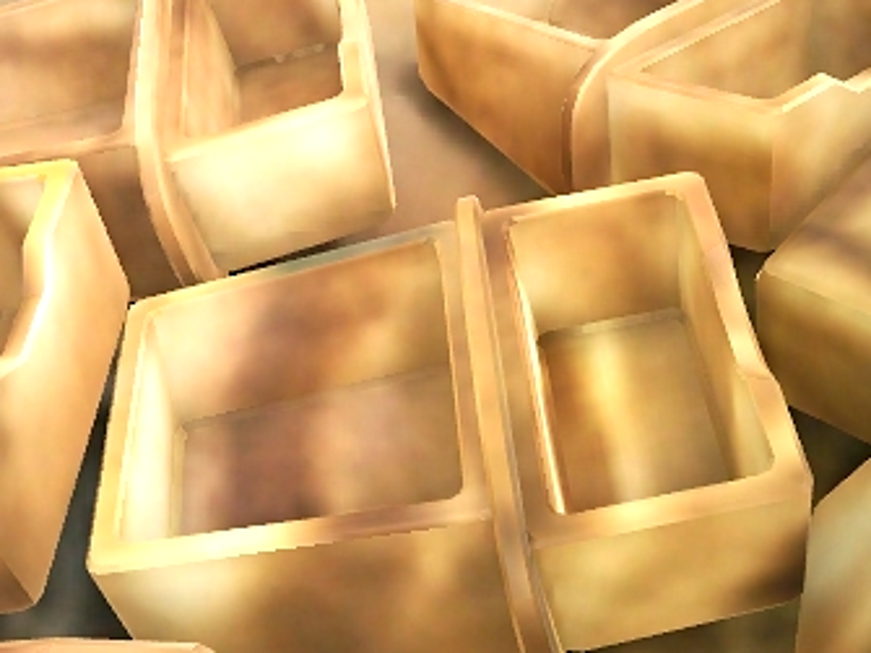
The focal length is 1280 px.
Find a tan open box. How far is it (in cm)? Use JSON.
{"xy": [263, 521], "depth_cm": 17.8}
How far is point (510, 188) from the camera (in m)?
0.24
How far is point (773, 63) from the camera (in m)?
0.24
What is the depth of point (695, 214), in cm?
17.5
